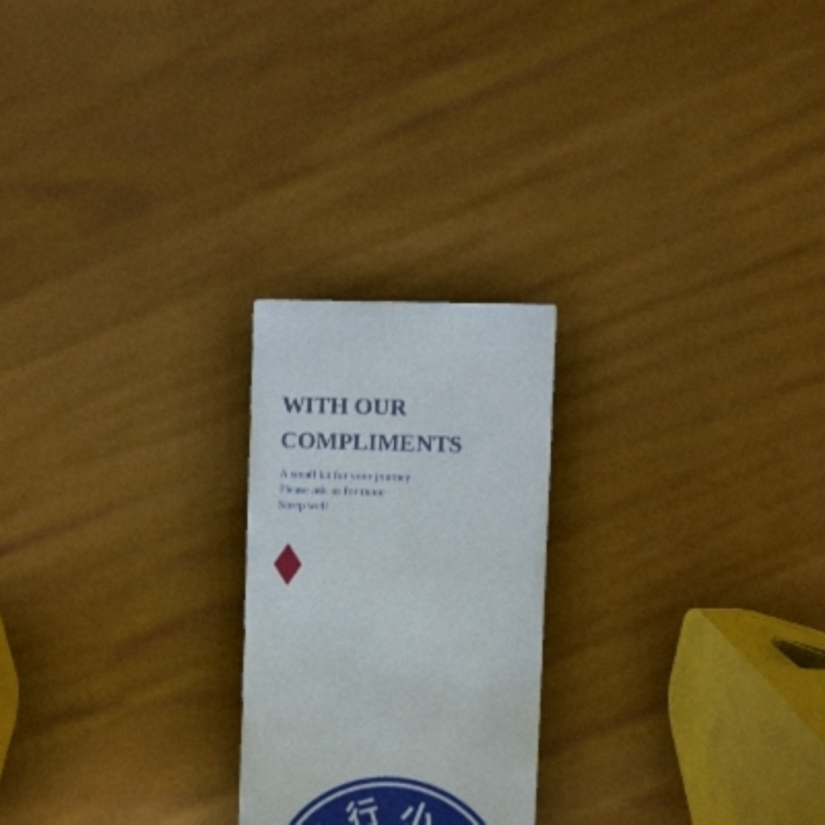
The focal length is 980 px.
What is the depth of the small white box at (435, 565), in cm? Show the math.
Physical span ~ 2.9 cm
Edge pixels: (245, 560), (546, 568)
Span in pixels = sqrt((546 - 245)**2 + (568 - 560)**2) = 301 px
Depth = focal length * physical span / span in pixels = 980 * 2.9 / 301 = 9.4 cm
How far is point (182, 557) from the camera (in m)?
0.11
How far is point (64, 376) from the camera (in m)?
0.11
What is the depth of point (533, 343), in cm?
9.2
